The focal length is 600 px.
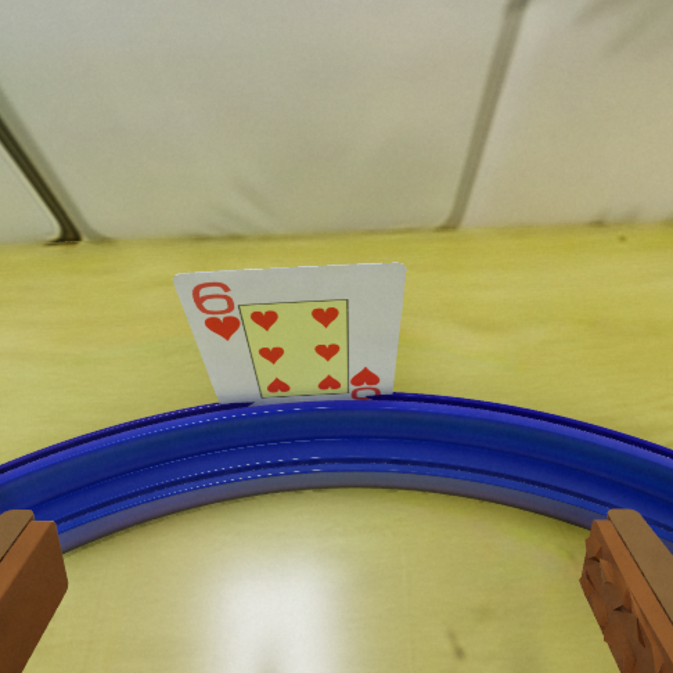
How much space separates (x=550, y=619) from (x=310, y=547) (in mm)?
90

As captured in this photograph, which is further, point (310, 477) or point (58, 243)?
point (58, 243)

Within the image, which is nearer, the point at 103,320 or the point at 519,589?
the point at 519,589

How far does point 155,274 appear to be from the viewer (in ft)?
0.97

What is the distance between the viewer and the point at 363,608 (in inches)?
8.67

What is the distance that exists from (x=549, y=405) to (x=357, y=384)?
0.10 m

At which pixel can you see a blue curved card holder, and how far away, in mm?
(107, 467), 218 mm

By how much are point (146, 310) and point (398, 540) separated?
0.509 ft

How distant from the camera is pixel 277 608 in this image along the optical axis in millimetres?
221

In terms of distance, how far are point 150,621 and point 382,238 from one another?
0.644 feet

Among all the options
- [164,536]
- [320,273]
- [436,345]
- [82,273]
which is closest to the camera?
[320,273]

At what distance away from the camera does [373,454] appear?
0.23 metres

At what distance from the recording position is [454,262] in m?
0.30

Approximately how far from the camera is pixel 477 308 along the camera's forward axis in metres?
0.28

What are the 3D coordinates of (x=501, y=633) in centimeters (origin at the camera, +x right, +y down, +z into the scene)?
(5.8, 10.5, 21.5)

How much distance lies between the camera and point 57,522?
219 millimetres

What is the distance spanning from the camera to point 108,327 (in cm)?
28.2

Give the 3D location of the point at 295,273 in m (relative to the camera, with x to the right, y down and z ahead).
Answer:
(-0.011, -0.017, 0.158)
